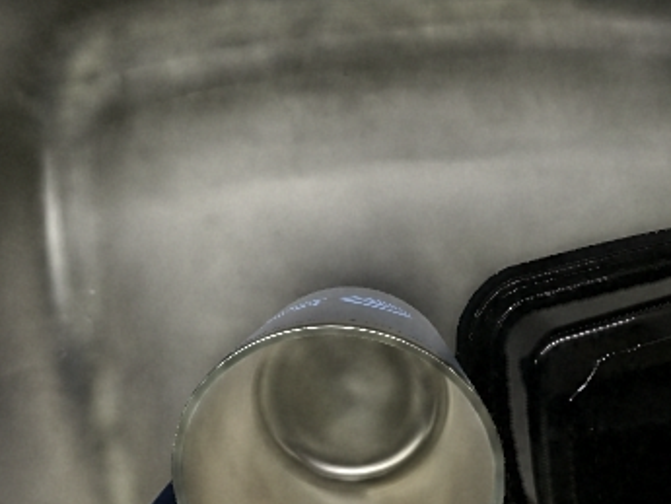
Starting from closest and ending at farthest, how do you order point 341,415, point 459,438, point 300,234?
point 459,438 → point 341,415 → point 300,234

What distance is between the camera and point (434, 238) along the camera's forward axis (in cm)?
22.5

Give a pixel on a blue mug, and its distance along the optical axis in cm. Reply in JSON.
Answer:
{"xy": [378, 487], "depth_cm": 20.3}

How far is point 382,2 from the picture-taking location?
0.21m

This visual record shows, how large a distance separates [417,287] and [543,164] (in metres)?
0.08

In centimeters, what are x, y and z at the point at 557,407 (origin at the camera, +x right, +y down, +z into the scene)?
(7.9, 5.5, 17.2)

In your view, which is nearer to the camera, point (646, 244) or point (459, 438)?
point (459, 438)

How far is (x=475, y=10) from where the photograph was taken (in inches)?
8.42

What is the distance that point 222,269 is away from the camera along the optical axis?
0.23m

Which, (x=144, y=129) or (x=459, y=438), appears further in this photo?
(x=144, y=129)

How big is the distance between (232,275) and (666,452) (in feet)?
0.65

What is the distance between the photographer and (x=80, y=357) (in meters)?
0.23

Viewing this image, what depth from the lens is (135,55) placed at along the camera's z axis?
0.23 meters

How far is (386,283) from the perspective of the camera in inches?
8.92

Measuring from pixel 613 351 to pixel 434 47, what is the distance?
0.483 ft

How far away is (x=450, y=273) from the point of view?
0.737ft

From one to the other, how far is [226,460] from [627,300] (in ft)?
0.52

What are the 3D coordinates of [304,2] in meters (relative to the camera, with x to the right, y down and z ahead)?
(-0.015, -0.108, 0.214)
